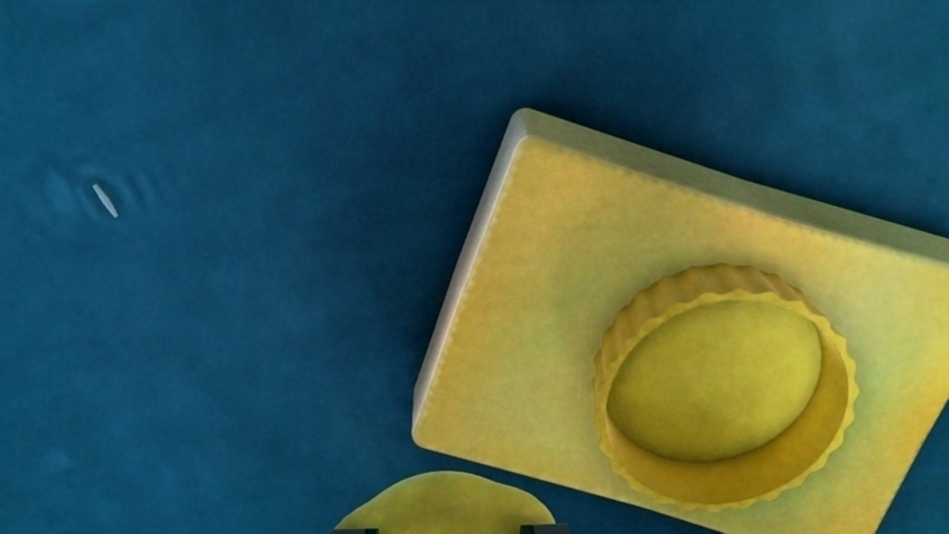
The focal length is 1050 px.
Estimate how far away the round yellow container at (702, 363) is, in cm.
18.3
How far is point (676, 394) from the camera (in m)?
0.202
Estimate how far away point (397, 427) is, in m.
0.237
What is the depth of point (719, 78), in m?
0.204
